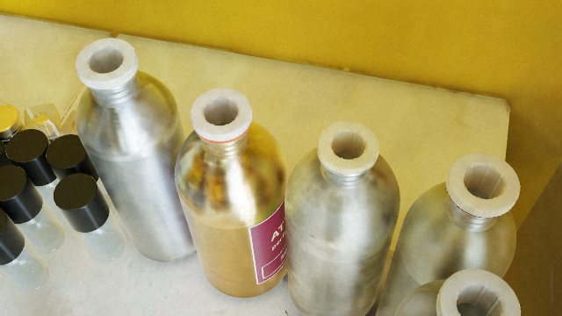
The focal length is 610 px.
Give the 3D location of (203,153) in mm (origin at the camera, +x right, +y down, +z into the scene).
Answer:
(-47, -3, 370)

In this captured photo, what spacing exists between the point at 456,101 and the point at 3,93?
0.443 m

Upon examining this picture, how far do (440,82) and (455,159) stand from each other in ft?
0.281

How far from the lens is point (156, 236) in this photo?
472 mm

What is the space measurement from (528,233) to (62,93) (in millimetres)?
542

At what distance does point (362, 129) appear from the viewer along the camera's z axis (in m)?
0.340

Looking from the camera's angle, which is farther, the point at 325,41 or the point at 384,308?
the point at 325,41

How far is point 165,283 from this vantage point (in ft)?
1.657

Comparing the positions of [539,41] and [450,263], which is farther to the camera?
[539,41]

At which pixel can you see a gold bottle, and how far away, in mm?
(228, 204), 374 mm

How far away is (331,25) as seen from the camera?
0.568 meters

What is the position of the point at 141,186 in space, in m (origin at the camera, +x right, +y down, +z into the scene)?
(-0.093, 0.019, 0.411)

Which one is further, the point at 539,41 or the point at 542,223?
the point at 542,223

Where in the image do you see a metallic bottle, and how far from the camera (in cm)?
[327,250], 36.7 cm

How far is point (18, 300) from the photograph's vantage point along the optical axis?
1.640 feet

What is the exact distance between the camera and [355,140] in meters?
0.345

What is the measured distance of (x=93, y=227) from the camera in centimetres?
46.3

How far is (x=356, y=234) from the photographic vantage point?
1.162ft

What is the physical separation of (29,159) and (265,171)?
20.0 cm
